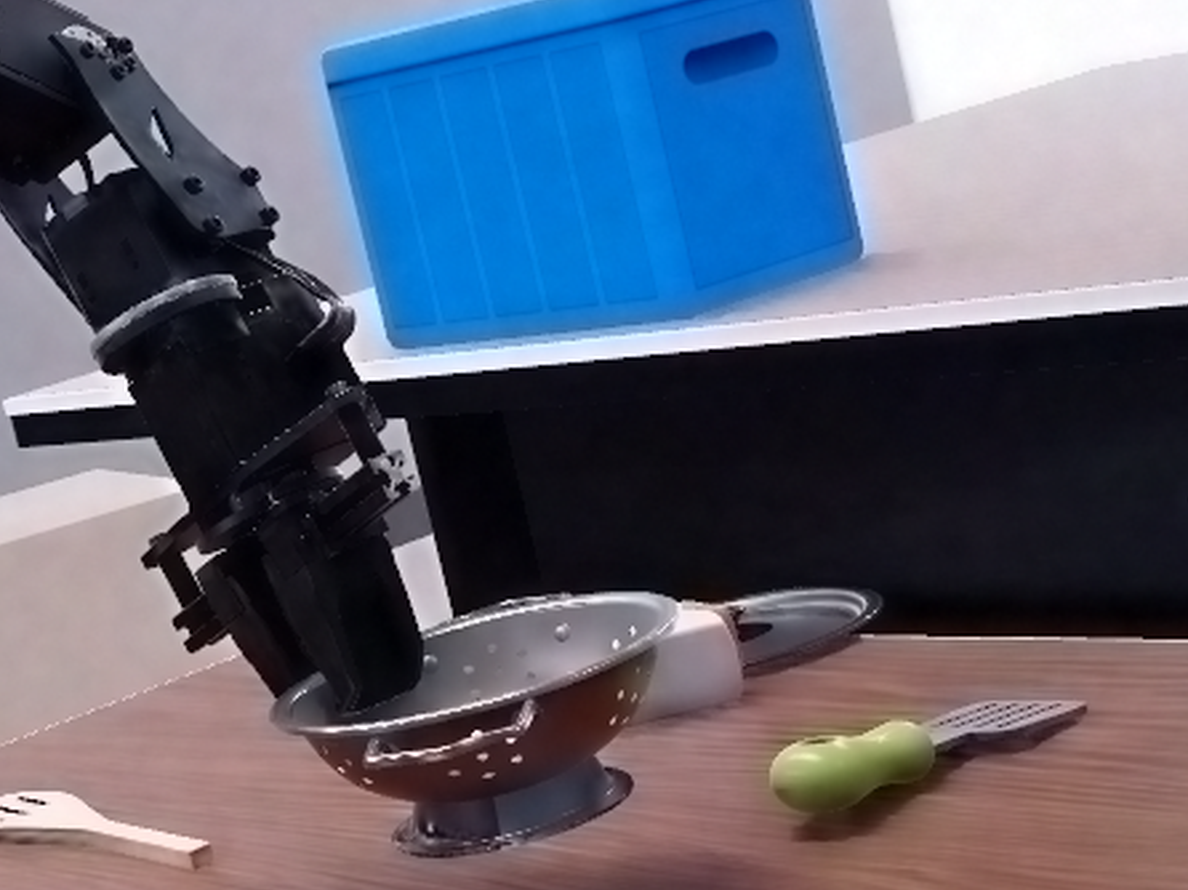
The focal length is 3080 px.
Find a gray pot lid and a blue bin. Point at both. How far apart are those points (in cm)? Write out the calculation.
Gray pot lid: pixel (763, 616), depth: about 97.9 cm
Blue bin: pixel (523, 107), depth: about 101.7 cm
Offset in the image plane: about 18.3 cm
Depth offset = 101.7 - 97.9 = 3.8 cm
Distance = sqrt(offset in the image plane^2 + depth offset^2) = sqrt(18.3^2 + 3.8^2) = 18.7 cm
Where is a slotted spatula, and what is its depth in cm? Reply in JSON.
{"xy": [805, 787], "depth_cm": 72.8}
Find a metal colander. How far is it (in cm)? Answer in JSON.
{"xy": [427, 734], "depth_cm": 67.2}
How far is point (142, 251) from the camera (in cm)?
74.2
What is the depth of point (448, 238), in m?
1.067
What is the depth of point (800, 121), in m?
1.019
